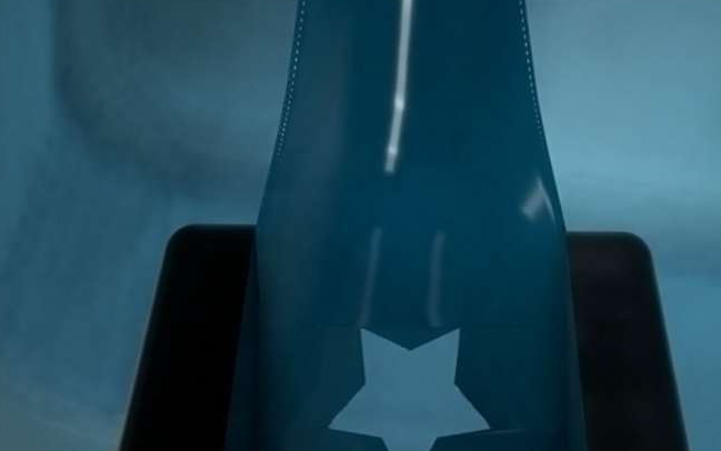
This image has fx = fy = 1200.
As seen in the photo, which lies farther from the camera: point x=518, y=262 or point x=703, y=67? Point x=703, y=67 is the more distant one.
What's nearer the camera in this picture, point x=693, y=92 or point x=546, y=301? That's point x=546, y=301.
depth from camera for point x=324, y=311 3.7 inches, roughly.
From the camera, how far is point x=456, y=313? Its depth is about 3.7 inches.
